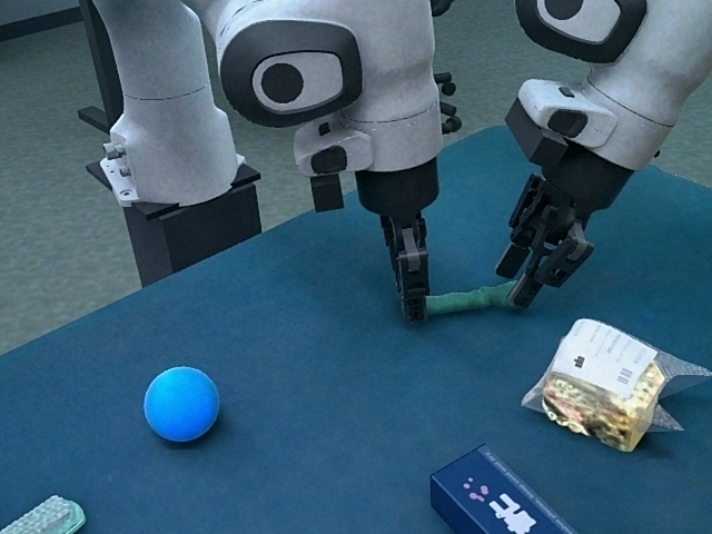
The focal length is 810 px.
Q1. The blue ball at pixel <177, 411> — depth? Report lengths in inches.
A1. 25.7 inches.

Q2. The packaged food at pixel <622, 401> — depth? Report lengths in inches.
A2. 24.6 inches.

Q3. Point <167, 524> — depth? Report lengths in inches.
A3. 24.2 inches.

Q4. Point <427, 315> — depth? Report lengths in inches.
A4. 32.2 inches.

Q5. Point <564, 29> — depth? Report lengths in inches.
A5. 26.4 inches.

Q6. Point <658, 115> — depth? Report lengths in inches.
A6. 26.7 inches.

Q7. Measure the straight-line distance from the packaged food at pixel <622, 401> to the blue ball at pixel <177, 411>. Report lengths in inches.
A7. 13.8 inches.

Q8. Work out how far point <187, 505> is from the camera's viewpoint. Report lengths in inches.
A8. 24.7 inches.

